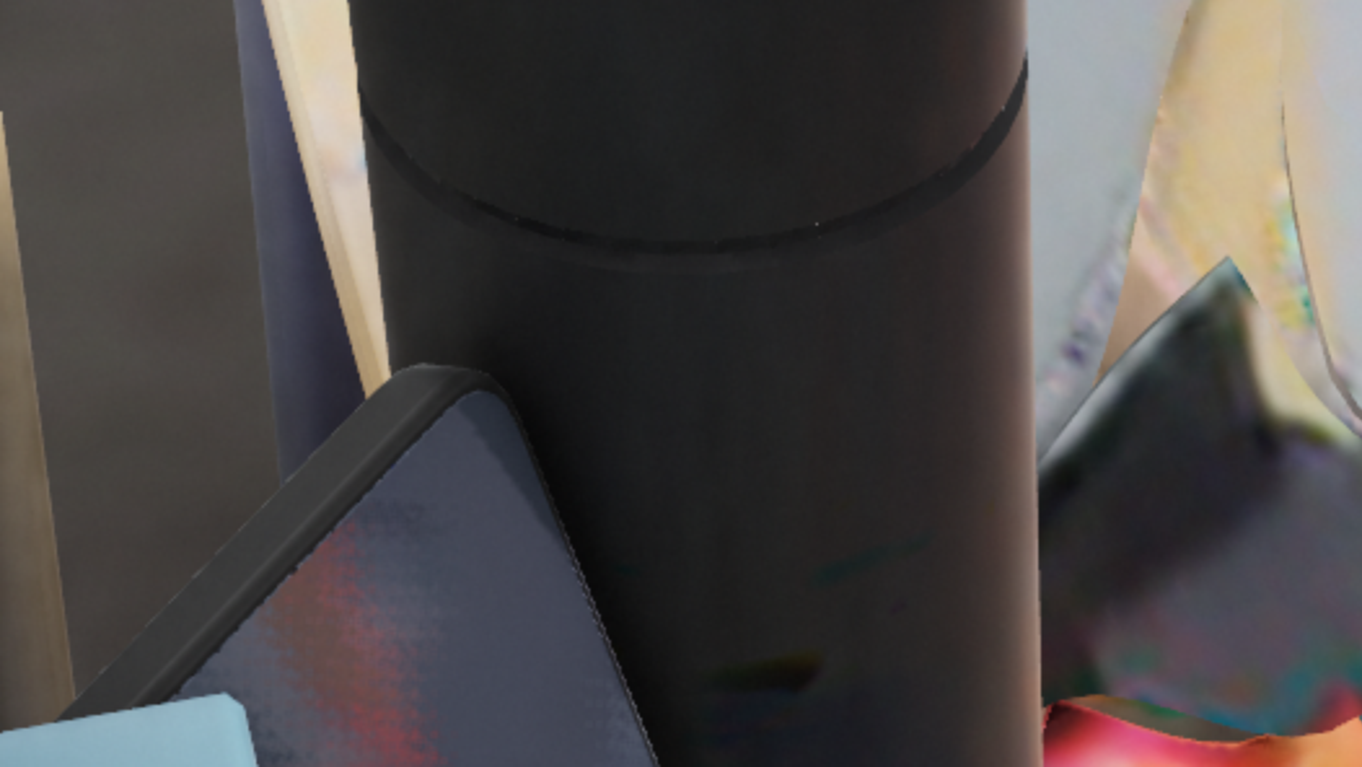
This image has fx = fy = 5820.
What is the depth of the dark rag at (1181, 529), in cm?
75.2
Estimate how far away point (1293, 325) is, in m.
0.80
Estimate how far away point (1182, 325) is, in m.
0.76
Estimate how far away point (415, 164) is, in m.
0.53
